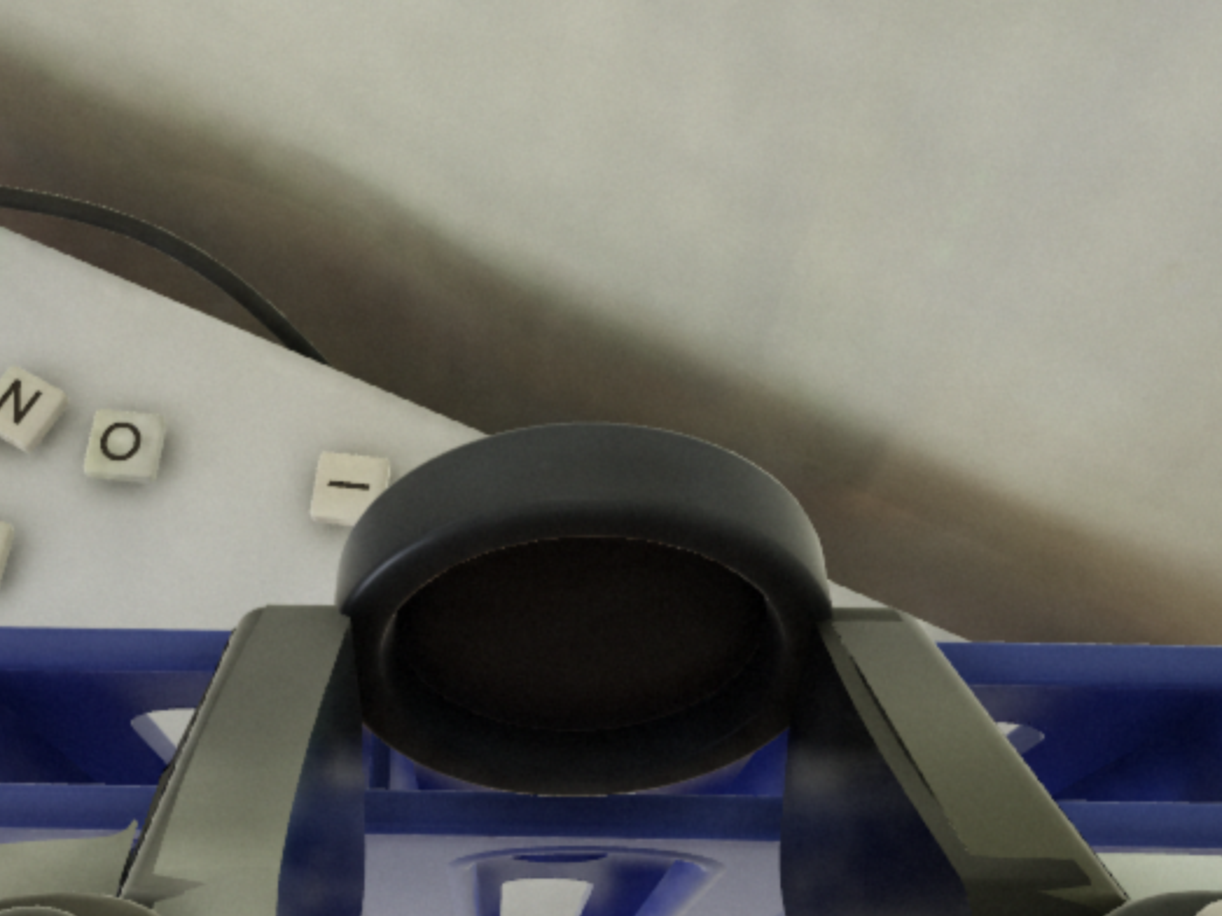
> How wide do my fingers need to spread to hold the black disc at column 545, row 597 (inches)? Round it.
1 inch
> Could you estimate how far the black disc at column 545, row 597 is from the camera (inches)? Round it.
4 inches
